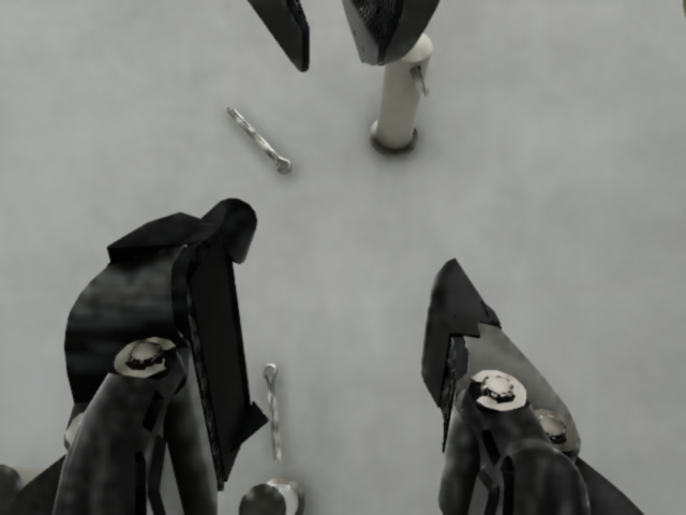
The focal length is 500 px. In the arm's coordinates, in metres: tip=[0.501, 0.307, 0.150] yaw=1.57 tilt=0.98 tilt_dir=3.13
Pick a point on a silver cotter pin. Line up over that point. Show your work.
Silver cotter pin: at (273, 438)
Going straight down, the gripper lands at: (337, 366)
Gap right in the picture ≈ -0.027 m
Gap up in the picture ≈ -0.030 m
Picture right, in the arm's axes = (cos(yaw), sin(yaw)) = (cos(1.57), sin(1.57)) = (0.001, 1.000)
Picture up, in the arm's axes = (-sin(yaw), cos(yaw)) = (-1.000, 0.001)
Move = gap right × picture right + gap up × picture up = -0.027 × (0.001, 1.000) + (-0.030) × (-1.000, 0.001) = (0.030, -0.027) m
Goal = tip + move = (0.501, 0.307) + (0.030, -0.027) = (0.531, 0.280) m
Length of the move = √(0.030² + (-0.027)²) = 0.040 m
Lined up already (within 0.02 m)? 0.040 ≥ 0.02, so no
